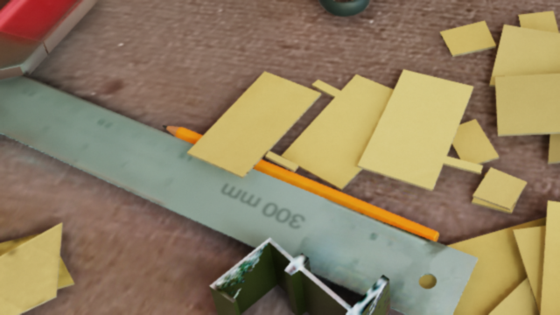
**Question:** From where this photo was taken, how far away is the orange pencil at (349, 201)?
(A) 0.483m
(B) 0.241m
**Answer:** A

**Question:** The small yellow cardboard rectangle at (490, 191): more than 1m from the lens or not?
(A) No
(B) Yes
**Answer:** A

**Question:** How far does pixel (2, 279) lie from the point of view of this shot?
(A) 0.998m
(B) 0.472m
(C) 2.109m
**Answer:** B

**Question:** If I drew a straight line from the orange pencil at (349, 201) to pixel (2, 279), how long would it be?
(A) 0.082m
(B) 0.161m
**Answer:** B

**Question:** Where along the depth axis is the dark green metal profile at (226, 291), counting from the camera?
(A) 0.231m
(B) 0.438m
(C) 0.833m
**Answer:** B

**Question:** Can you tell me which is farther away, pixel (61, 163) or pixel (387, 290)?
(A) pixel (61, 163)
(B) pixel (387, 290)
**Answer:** A

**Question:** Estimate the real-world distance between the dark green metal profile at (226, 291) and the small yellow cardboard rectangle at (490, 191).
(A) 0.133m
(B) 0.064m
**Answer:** A

